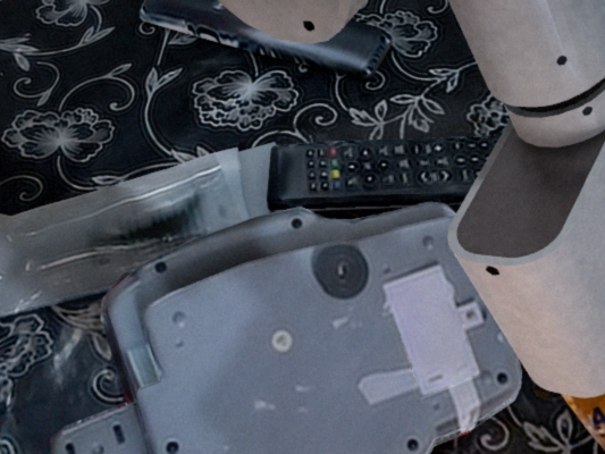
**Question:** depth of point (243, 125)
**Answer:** About 553mm.

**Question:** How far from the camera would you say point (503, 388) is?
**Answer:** Maybe 412mm.

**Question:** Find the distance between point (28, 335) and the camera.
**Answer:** Estimated at 474mm.

